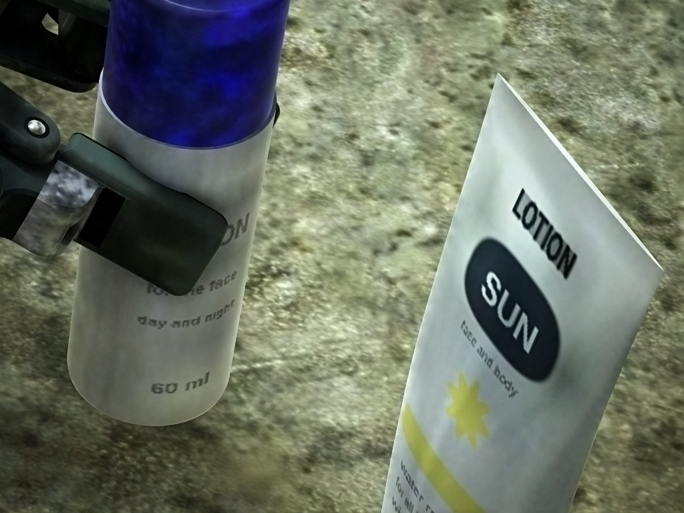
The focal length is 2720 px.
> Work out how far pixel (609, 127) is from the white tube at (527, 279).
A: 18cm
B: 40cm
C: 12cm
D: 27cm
D: 27cm
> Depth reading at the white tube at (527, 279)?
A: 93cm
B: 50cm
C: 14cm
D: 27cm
B: 50cm
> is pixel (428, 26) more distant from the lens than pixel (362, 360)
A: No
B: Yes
B: Yes
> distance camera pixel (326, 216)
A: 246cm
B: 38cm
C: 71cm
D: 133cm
C: 71cm
